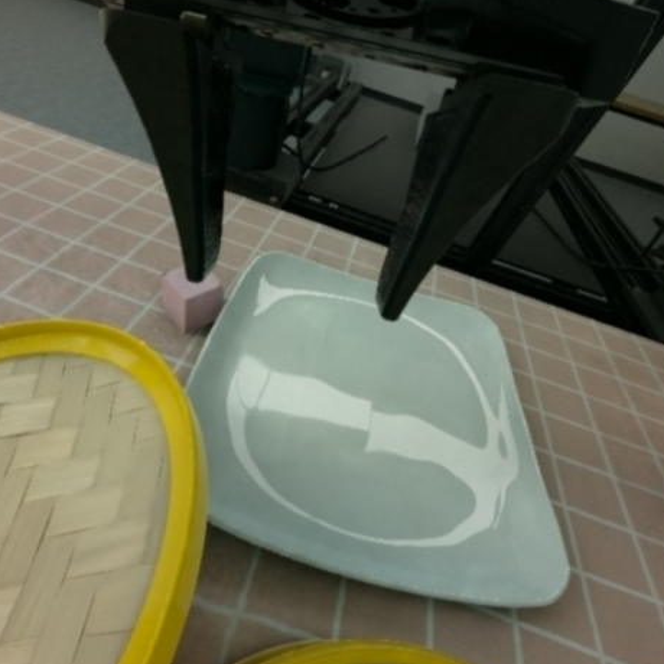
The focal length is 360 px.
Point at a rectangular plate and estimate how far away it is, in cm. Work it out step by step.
Pixel: (410, 451)
Opposite edges: (189, 377), (543, 481)
Span in the image = sqrt((543 - 189)**2 + (481 - 377)**2) = 369 px
True span ~ 24.1 cm
Distance = focal length * true span / span in the image = 360 * 24.1 / 369 = 23.5 cm
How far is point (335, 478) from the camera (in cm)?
21.9
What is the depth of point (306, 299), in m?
0.32
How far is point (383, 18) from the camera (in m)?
0.11
